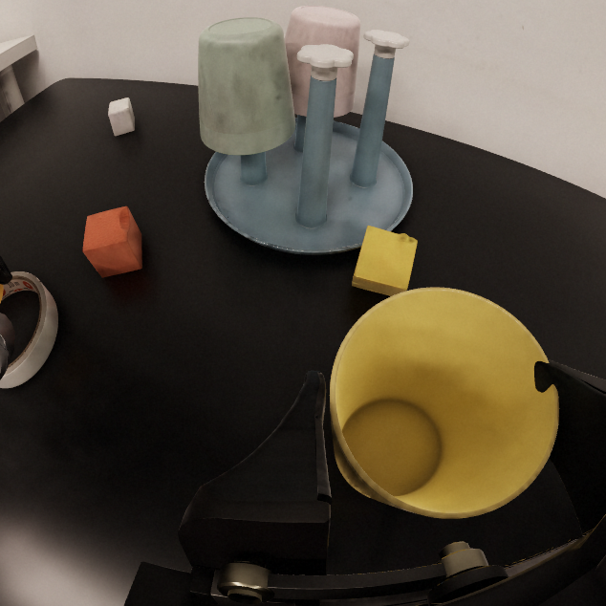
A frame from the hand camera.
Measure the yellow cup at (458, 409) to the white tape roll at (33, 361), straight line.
25.1 centimeters
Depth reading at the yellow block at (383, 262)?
20.3 centimeters
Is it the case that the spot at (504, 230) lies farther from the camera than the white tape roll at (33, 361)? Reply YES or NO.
YES
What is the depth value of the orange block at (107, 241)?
20.6 centimeters
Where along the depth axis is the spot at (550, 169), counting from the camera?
32.3 centimeters
